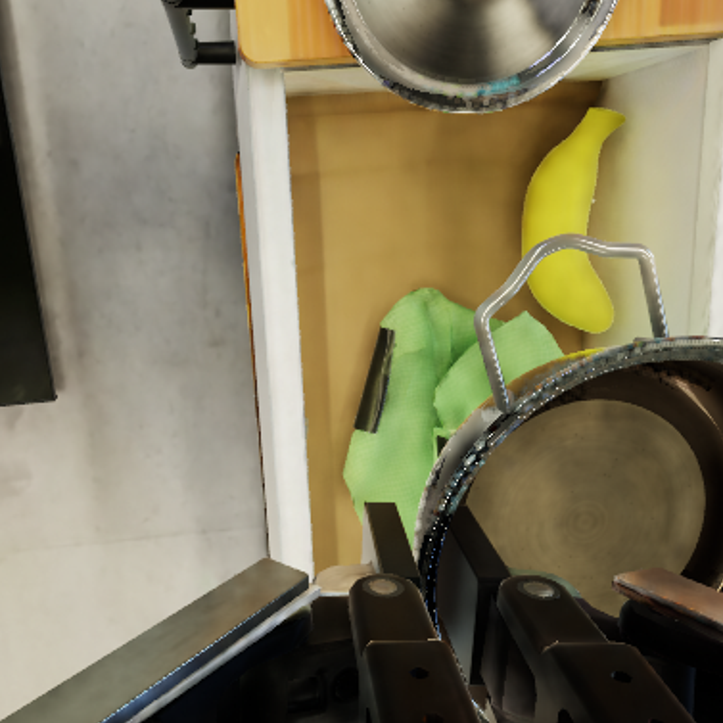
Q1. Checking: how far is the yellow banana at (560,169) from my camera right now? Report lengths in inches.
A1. About 13.4 in.

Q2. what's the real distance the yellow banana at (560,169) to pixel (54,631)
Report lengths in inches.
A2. About 31.7 in.

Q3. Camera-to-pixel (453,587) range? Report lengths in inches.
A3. About 5.9 in.

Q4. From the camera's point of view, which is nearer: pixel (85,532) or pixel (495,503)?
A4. Pixel (495,503).

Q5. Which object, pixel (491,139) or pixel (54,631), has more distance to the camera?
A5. Pixel (54,631).

